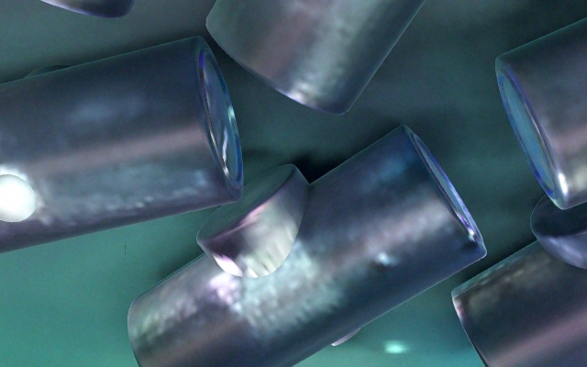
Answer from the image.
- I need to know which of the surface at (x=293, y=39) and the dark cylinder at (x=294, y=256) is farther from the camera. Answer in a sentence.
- The dark cylinder at (x=294, y=256), it's more distant.
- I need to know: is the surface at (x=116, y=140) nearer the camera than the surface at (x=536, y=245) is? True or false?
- True
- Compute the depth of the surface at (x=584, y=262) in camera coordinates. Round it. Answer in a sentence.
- I'd estimate 21 centimetres.
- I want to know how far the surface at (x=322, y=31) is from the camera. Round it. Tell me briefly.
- 17 centimetres from the camera.
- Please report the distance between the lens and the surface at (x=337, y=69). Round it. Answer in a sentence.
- I'd say 18 centimetres.
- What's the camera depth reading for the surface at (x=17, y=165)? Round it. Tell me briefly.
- Maybe 18 centimetres.
